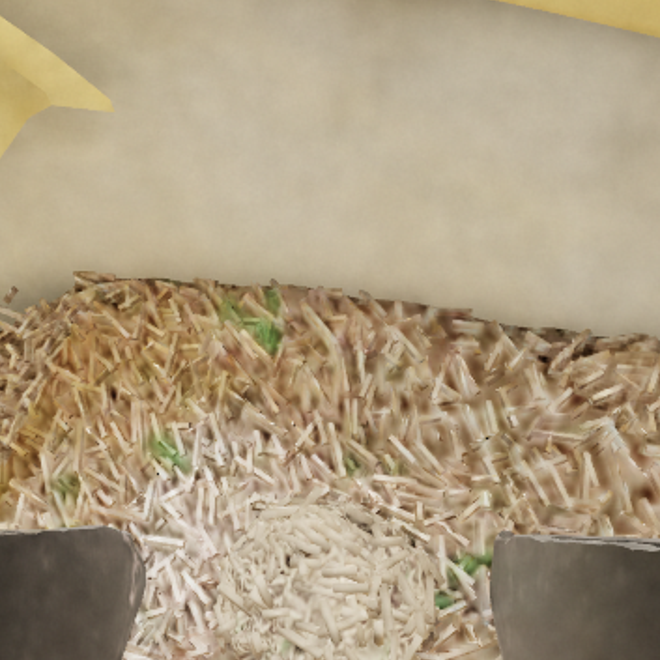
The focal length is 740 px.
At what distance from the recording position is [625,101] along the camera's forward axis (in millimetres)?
101

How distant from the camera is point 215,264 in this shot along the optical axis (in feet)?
0.496

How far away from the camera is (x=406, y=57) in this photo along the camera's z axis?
10.7 centimetres

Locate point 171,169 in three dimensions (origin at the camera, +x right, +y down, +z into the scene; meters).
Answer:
(-0.027, -0.027, 0.135)

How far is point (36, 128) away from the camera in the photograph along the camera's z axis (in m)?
0.135

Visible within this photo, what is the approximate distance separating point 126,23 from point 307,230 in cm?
4.2

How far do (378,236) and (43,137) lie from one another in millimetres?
61

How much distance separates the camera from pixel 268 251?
0.144 metres

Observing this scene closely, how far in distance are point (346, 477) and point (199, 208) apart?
56 mm

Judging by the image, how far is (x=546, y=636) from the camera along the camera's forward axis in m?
0.079

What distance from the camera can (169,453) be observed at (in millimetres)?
140

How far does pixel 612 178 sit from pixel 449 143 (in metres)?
0.024

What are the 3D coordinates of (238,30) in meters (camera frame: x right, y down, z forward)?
(-0.013, -0.041, 0.112)

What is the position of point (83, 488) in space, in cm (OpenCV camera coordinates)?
(-4.8, 3.1, 14.2)

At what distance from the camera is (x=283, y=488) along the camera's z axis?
129 millimetres

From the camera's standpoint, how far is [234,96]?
0.393 ft
